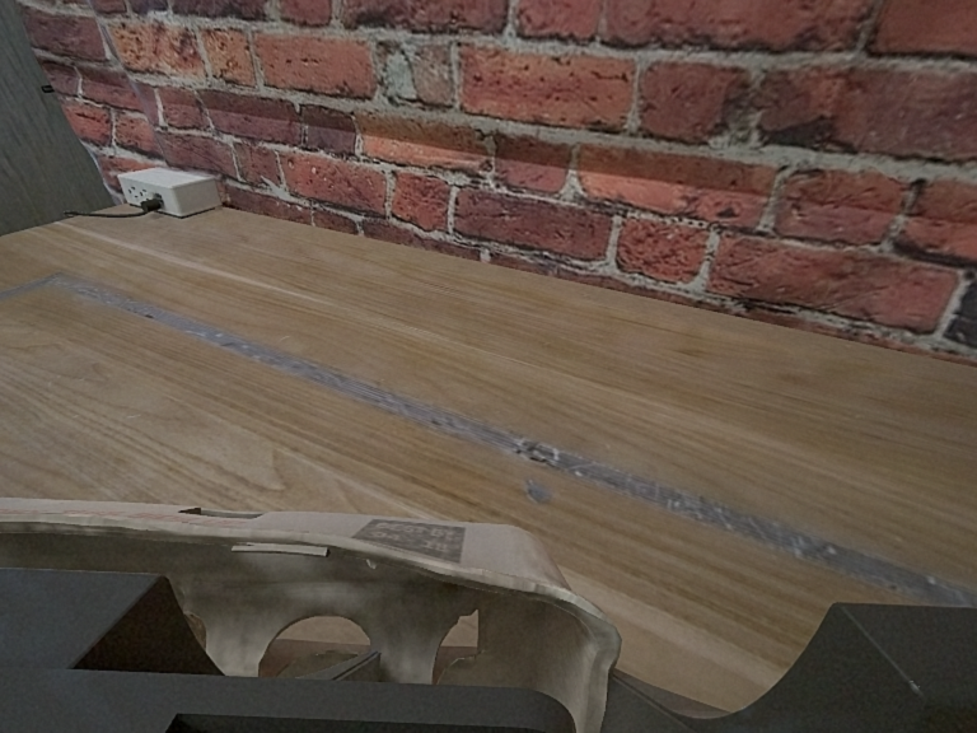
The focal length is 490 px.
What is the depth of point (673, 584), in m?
0.26
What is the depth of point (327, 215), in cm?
70.2
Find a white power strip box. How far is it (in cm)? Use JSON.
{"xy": [180, 187], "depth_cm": 71.5}
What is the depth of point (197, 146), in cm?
77.3
